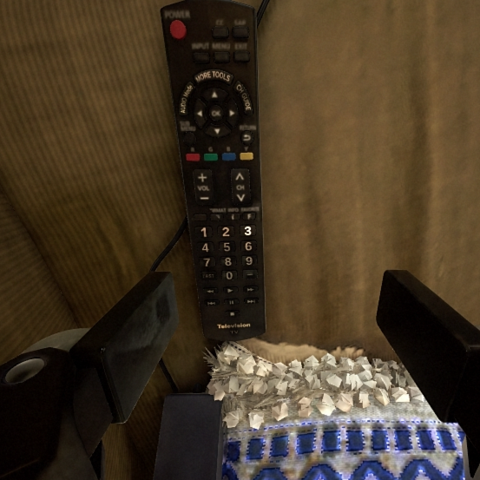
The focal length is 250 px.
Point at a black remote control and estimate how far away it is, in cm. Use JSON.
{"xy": [211, 32], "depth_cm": 13.2}
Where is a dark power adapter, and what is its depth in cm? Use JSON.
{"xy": [200, 465], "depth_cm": 19.1}
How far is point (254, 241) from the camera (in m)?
0.171
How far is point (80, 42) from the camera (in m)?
0.146
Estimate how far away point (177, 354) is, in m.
0.213
